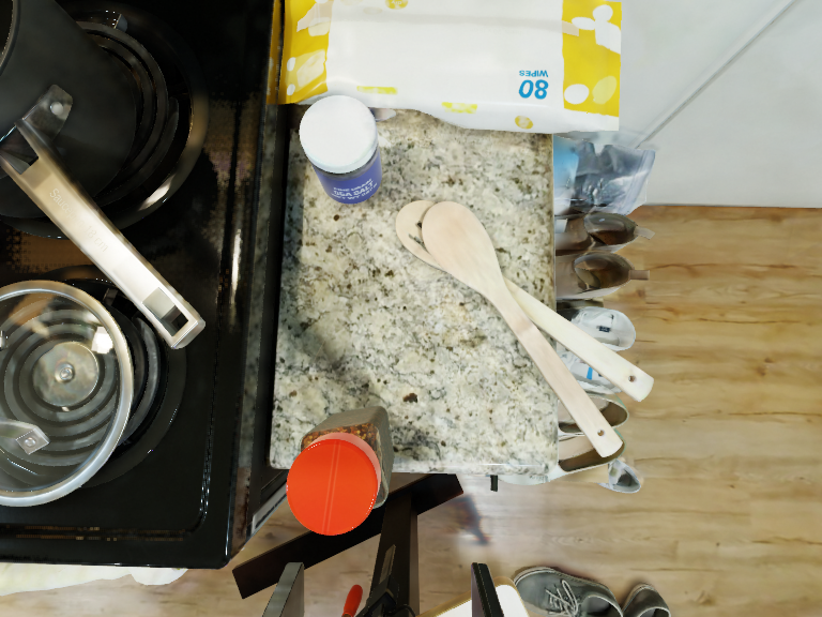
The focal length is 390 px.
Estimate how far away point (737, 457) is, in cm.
118.9
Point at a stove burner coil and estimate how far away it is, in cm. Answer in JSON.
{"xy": [163, 119], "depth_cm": 35.0}
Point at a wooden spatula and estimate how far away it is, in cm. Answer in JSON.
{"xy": [595, 360], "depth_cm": 37.8}
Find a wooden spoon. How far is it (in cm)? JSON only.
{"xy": [470, 240], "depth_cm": 38.4}
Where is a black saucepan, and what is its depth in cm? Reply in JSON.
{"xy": [81, 85], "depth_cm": 28.5}
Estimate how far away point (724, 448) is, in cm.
119.3
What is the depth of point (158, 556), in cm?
31.0
